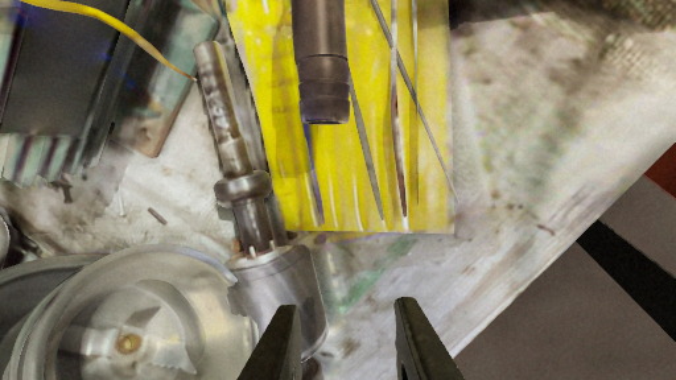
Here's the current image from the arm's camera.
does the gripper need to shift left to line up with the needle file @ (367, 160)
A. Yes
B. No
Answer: B
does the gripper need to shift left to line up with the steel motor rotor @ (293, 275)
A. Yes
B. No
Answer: A
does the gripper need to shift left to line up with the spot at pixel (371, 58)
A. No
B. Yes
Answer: A
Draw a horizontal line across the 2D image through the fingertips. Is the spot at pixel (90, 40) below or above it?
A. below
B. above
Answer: B
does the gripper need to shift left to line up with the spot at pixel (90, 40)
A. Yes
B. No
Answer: A
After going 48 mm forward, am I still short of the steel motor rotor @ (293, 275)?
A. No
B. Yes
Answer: B
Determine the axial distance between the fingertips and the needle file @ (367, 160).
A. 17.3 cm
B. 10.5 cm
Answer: B
